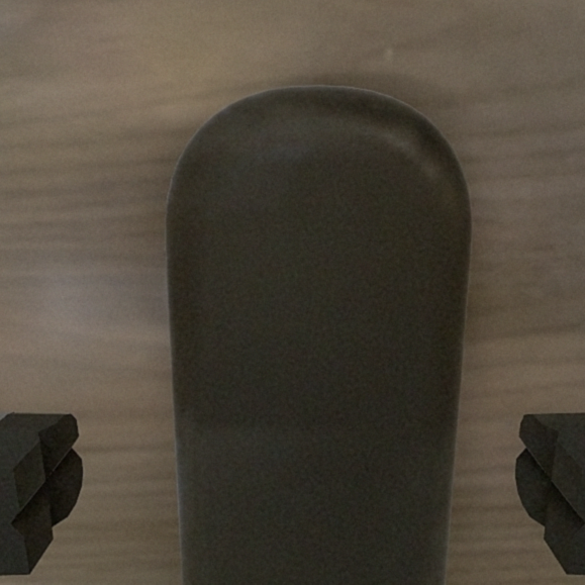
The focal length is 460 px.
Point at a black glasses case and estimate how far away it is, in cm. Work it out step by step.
Location: (309, 415)
Endpoints: (169, 334), (464, 334)
Size in the image = 464 − 169 = 295 px
Physical size ≈ 5.9 cm
Depth = focal length × physical size / size in the image = 460 × 5.9 / 295 = 9.2 cm
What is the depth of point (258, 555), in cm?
9.9
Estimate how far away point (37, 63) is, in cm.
11.4
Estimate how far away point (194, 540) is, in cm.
10.0
